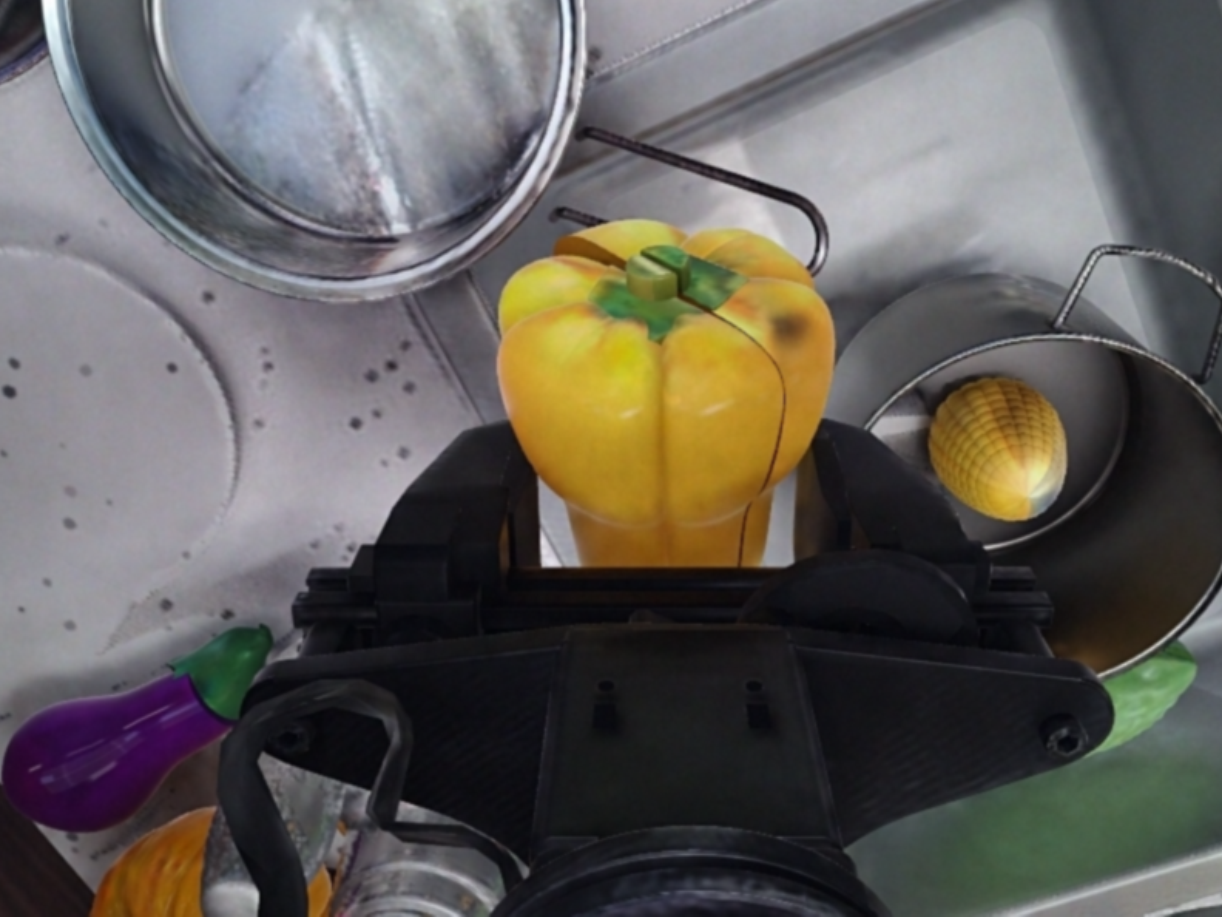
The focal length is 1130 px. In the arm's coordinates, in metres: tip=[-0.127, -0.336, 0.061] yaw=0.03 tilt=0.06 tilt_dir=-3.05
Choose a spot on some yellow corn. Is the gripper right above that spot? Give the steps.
Yellow corn: pixel (989, 468)
Going straight down, the gripper lands at: (669, 449)
Error right in the picture: about 0.080 m
Error up in the picture: about -0.039 m
Picture right, in the arm's axes = (cos(yaw), sin(yaw)) = (cos(0.03), sin(0.03)) = (1.000, 0.030)
Picture up, in the arm's axes = (-sin(yaw), cos(yaw)) = (-0.030, 1.000)
Move = error right * picture right + error up * picture up = 0.080 * (1.000, 0.030) + (-0.039) * (-0.030, 1.000) = (0.081, -0.037) m
Goal = tip + move = (-0.127, -0.336) + (0.081, -0.037) = (-0.046, -0.373) m
Length of the move = sqrt(0.081^2 + (-0.037)^2) = 0.089 m
Lined up (within 0.02 m)? 0.089 >= 0.02, so no
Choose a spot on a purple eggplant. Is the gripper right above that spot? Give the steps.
Purple eggplant: pixel (70, 749)
Going straight down, the gripper lands at: (669, 449)
Error right in the picture: about -0.146 m
Error up in the picture: about -0.096 m
Picture right, in the arm's axes = (cos(yaw), sin(yaw)) = (cos(0.03), sin(0.03)) = (1.000, 0.030)
Picture up, in the arm's axes = (-sin(yaw), cos(yaw)) = (-0.030, 1.000)
Move = error right * picture right + error up * picture up = -0.146 * (1.000, 0.030) + (-0.096) * (-0.030, 1.000) = (-0.143, -0.100) m
Goal = tip + move = (-0.127, -0.336) + (-0.143, -0.100) = (-0.270, -0.436) m
Length of the move = sqrt((-0.143)^2 + (-0.100)^2) = 0.174 m
Lined up (within 0.02 m)? 0.174 >= 0.02, so no
